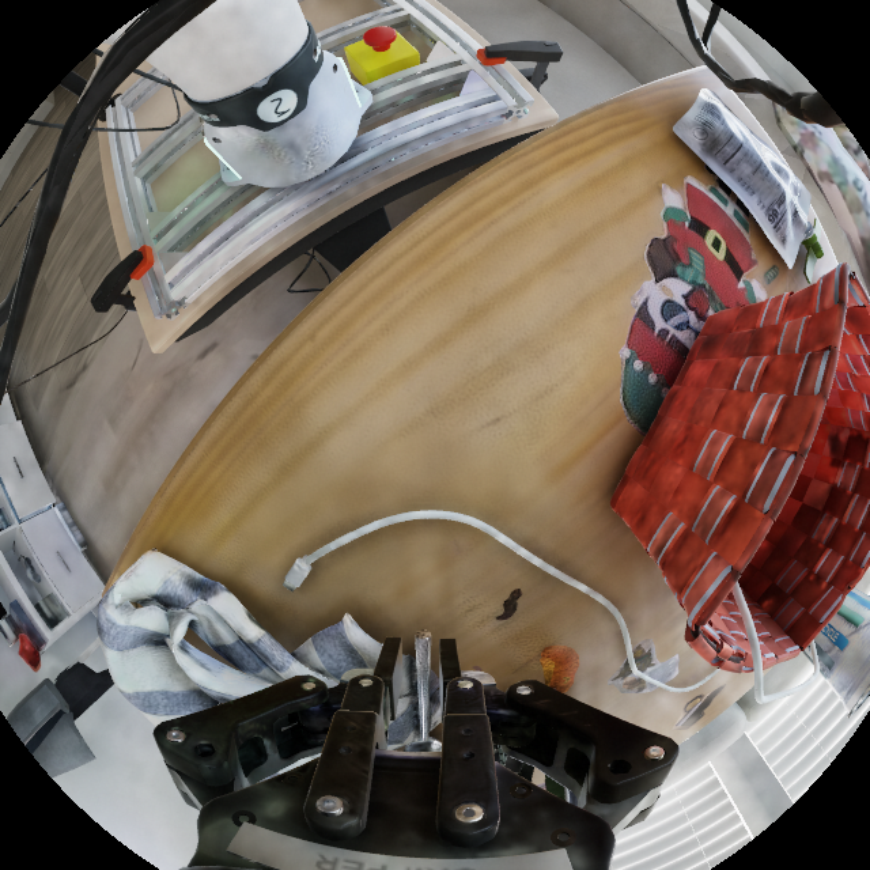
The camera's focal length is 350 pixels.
Operator: Does point (494, 597) lie closer than 100mm to the tips of the claw? True or false?
Robot: True.
Operator: Does the white cable at (301, 567) lie closer than 90mm to the tips of the claw? True or false?
Robot: True.
Operator: Does point (320, 102) lie closer than 180mm to the tips of the claw? True or false?
Robot: False.
Operator: Does point (263, 519) lie closer than 200mm to the tips of the claw? True or false?
Robot: True.
